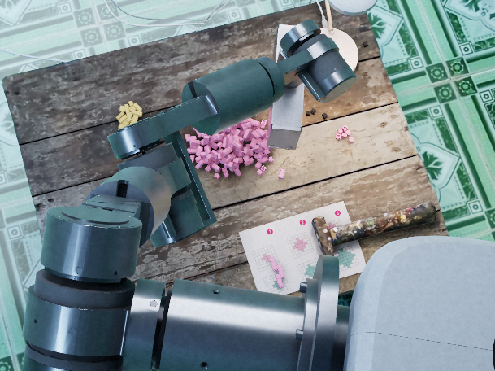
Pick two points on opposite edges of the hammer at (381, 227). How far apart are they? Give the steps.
Actual span ≈ 19.3 cm
Edges: (316, 237), (433, 221)
Apparent span = sqrt((433 - 316)^2 + (237 - 221)^2) = 118 px
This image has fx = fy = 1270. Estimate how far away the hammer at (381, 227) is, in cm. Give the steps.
Depth = focal length * actual span / apparent span = 1270 * 19.3 / 118 = 207.7 cm
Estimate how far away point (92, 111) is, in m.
2.06
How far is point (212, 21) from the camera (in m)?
2.46
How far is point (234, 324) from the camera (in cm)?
110.3
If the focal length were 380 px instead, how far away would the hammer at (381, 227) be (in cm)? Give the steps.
Depth = focal length * actual span / apparent span = 380 * 19.3 / 118 = 62.2 cm
